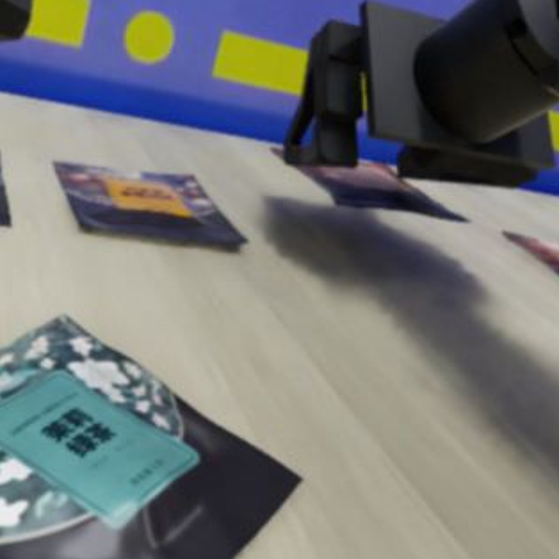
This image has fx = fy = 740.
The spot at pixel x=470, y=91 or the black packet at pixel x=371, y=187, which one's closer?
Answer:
The spot at pixel x=470, y=91
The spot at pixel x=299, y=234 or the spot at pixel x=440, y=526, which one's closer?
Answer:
The spot at pixel x=440, y=526
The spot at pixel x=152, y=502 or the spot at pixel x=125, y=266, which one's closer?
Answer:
The spot at pixel x=152, y=502
